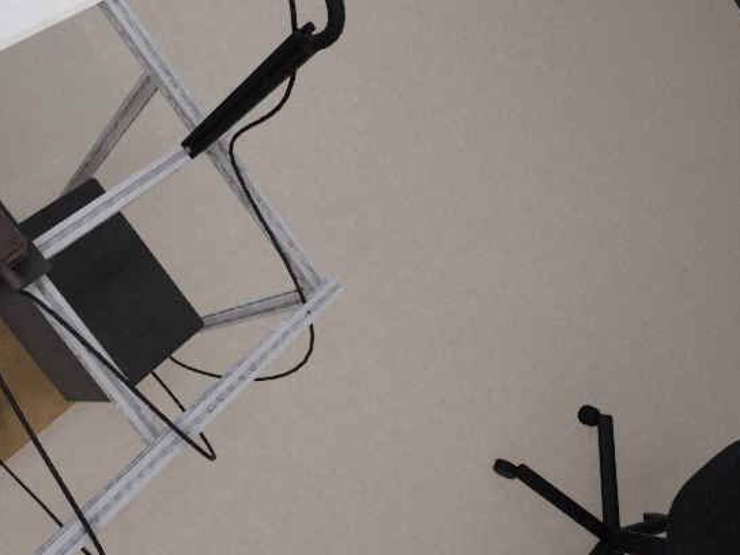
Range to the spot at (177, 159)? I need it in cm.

62.4 centimetres

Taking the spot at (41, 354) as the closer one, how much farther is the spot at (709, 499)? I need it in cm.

53.3 centimetres

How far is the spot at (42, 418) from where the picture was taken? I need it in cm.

97.9 centimetres

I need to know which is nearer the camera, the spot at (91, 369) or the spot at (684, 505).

the spot at (91, 369)

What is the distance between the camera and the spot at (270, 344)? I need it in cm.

64.7 centimetres

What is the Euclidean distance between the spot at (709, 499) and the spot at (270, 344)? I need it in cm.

114.6 centimetres

